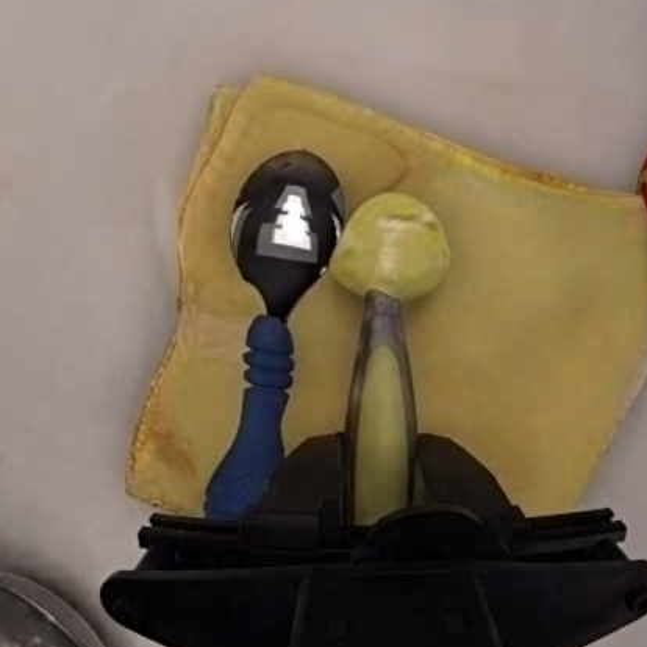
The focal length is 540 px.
[INFO] the blue-handled spoon at pixel (283,264) left or right of hand: left
[INFO] the silver metal bowl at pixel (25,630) left or right of hand: left
[INFO] wrist image vertical delta from the tool axis to the silver metal bowl (centimeters; use signs: + is up): -11
[INFO] the silver metal bowl depth along approach from the jaw tips (centimeters): 3
